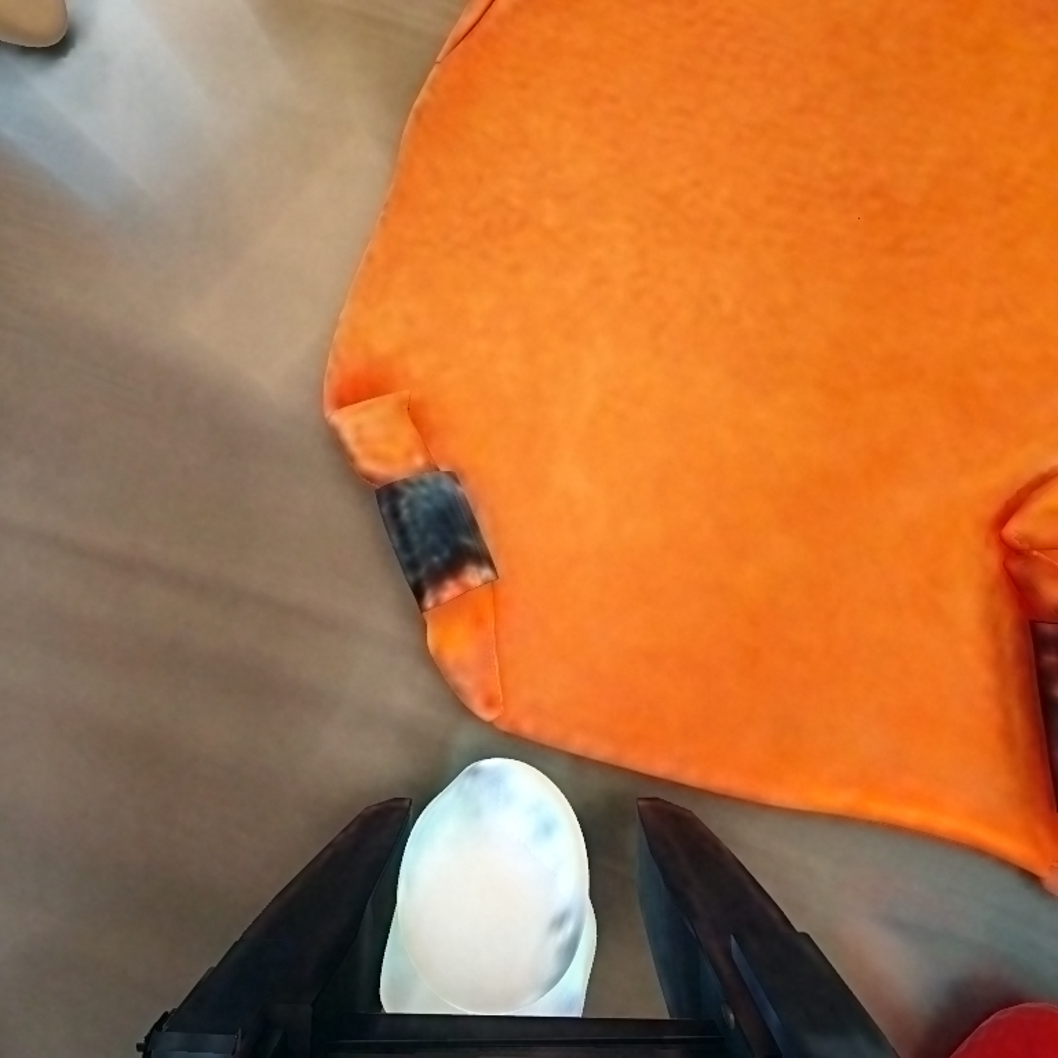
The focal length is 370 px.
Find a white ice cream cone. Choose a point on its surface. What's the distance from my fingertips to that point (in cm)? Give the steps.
Where the fingertips would meet: at (523, 841), depth: about 9.0 cm
White ice cream cone: at (495, 879), depth: about 6.1 cm
Ahead = object depth - fingertip depth = 6.1 - 9.0 = -2.9 cm
Right of the fingertips: about -0.4 cm
Down from the fingertips: about -1.9 cm
Straight-line distance = sqrt(ahead^2 + right^2 + down^2) = sqrt((-2.9)^2 + (-0.4)^2 + (-1.9)^2) = 3.5 cm
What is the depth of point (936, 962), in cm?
9.4
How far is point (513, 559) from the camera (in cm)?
10.0
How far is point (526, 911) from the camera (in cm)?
6.0
